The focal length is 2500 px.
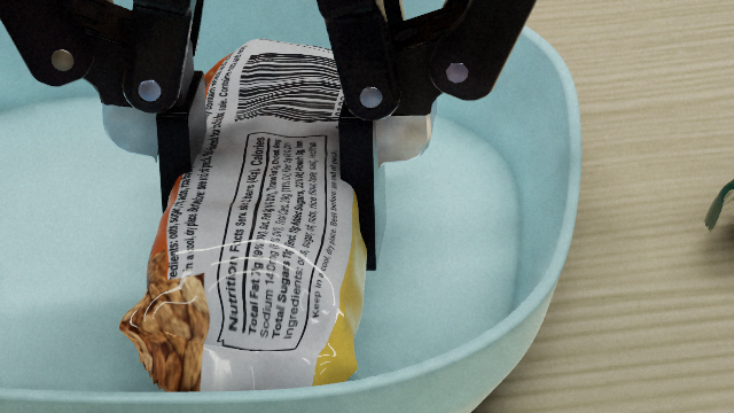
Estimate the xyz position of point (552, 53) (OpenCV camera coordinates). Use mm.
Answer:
(44, -37, 597)

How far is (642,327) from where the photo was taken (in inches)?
21.72

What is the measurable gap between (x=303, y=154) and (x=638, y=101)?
0.448 ft

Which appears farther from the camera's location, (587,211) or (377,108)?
(587,211)

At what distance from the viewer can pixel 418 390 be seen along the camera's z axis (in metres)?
0.49

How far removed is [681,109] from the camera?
63.5 cm

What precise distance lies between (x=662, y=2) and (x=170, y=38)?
215 millimetres

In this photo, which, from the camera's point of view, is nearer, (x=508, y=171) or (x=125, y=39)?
(x=125, y=39)

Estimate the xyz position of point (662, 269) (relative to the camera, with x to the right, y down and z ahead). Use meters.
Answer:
(0.068, 0.014, 0.572)

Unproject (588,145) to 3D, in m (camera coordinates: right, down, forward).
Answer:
(0.055, -0.015, 0.622)

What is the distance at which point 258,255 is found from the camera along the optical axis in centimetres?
50.0

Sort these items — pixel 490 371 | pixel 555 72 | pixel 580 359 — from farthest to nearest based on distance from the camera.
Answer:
pixel 555 72 → pixel 580 359 → pixel 490 371

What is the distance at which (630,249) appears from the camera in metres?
0.58

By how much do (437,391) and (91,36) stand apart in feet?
0.34

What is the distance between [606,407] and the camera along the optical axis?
1.728 ft

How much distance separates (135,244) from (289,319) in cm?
9.1

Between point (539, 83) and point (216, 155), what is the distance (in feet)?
0.33

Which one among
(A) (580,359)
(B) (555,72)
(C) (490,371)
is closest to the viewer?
(C) (490,371)

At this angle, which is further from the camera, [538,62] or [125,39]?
[538,62]

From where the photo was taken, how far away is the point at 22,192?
604mm

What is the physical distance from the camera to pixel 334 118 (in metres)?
0.55

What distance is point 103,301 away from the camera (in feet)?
1.84

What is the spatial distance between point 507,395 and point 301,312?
58 mm
